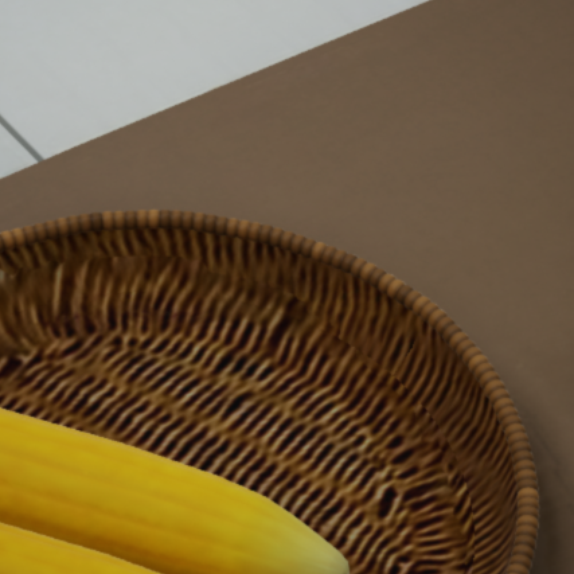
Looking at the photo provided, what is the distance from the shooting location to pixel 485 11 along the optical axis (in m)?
1.228

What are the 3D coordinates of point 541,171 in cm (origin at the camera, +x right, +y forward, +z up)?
(11.0, 114.7, 5.0)

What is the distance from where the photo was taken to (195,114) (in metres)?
1.161

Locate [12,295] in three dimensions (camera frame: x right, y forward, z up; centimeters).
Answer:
(-10.8, 104.7, -0.3)

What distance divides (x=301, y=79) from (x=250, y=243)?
15.4 cm

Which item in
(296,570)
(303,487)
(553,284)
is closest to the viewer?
(296,570)

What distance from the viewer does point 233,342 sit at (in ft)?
3.437

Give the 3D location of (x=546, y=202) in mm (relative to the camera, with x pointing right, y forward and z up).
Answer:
(110, 1132, 36)

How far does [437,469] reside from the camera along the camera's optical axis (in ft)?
3.279

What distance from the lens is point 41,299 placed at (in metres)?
1.050

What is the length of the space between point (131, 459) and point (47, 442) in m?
0.030

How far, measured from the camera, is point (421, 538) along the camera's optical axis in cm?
97.8

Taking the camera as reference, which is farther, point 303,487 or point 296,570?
point 303,487

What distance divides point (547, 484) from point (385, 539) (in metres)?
0.073

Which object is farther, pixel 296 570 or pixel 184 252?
pixel 184 252

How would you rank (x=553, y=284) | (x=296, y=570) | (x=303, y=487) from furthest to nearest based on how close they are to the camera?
(x=553, y=284)
(x=303, y=487)
(x=296, y=570)

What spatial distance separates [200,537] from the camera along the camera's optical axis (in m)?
0.923

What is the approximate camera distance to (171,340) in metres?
1.048

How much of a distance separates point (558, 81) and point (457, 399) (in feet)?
0.777

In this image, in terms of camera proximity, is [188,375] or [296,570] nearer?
[296,570]

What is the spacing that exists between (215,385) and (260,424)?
27mm

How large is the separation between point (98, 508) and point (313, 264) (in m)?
0.165

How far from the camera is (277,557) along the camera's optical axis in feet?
3.030
